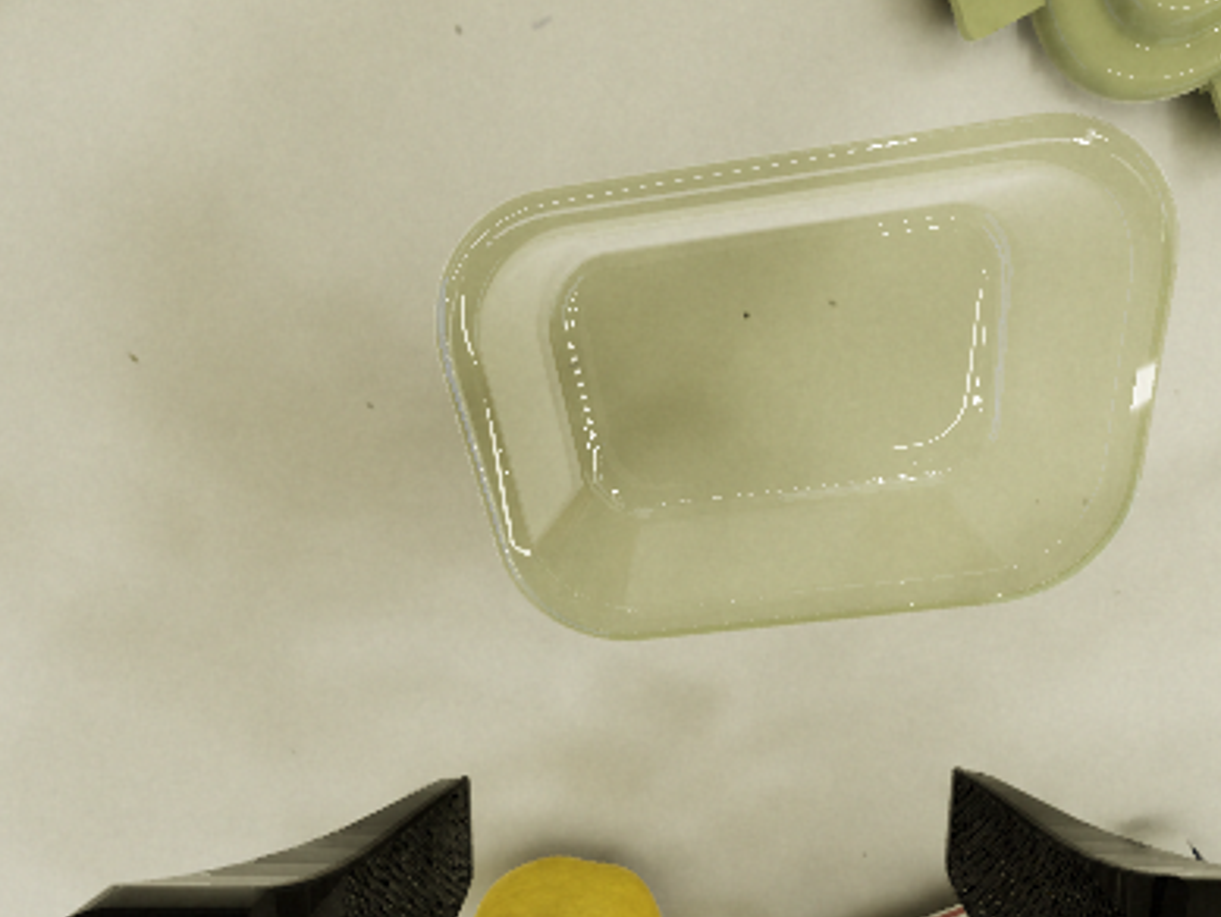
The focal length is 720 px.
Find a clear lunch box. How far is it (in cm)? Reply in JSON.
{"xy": [918, 337], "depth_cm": 18.3}
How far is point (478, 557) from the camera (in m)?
0.22
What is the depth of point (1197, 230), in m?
0.18
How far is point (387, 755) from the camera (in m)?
0.26
